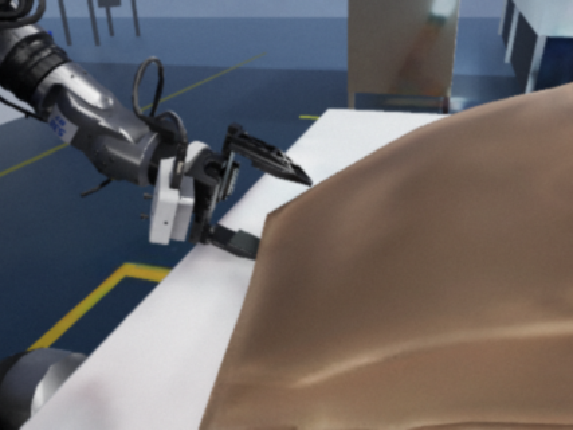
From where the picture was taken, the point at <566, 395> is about 20 cm away.
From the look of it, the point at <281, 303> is 34 cm from the camera.
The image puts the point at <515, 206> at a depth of 34 cm.
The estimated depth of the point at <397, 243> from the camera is 35 cm.
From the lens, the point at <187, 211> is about 39 cm away.
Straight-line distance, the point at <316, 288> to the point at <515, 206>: 15 cm.
